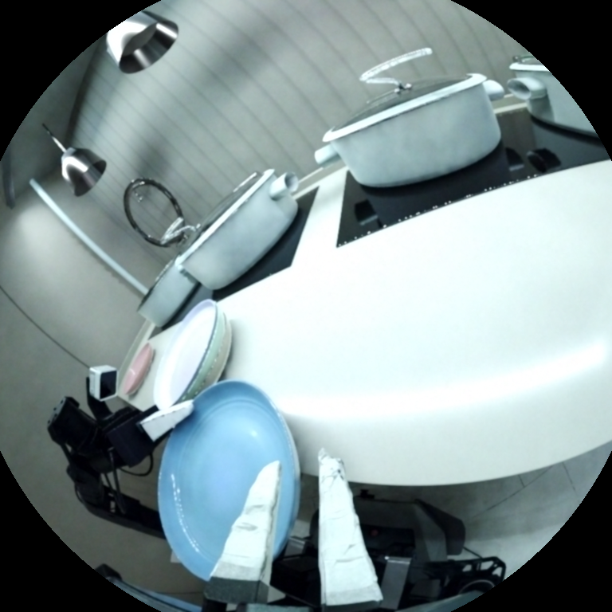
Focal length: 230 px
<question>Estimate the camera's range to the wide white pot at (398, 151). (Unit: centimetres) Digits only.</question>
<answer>25.4</answer>
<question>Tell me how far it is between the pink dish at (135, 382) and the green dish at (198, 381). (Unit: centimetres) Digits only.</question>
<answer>44.6</answer>
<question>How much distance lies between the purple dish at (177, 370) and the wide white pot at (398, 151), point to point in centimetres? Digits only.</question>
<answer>49.0</answer>
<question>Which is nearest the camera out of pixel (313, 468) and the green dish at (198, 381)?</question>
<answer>pixel (313, 468)</answer>
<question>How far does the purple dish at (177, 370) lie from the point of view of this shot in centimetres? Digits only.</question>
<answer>35.5</answer>
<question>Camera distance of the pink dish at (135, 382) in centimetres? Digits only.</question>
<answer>50.7</answer>
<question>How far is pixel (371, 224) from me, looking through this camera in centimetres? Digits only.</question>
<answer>29.3</answer>
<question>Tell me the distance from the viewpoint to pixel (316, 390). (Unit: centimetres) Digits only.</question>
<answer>19.2</answer>
